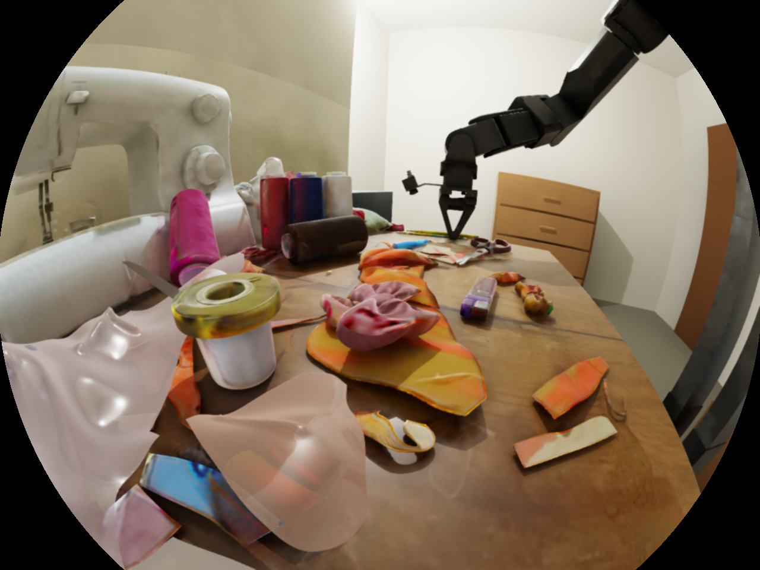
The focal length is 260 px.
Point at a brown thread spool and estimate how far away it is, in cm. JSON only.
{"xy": [307, 246], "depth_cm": 29.0}
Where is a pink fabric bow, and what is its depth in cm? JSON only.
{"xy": [382, 307], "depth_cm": 15.5}
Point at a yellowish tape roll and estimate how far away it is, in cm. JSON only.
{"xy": [194, 313], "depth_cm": 9.2}
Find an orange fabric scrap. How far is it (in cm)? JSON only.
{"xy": [578, 382], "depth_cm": 11.5}
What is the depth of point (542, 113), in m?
0.40
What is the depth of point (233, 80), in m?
0.46
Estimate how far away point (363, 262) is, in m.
0.28
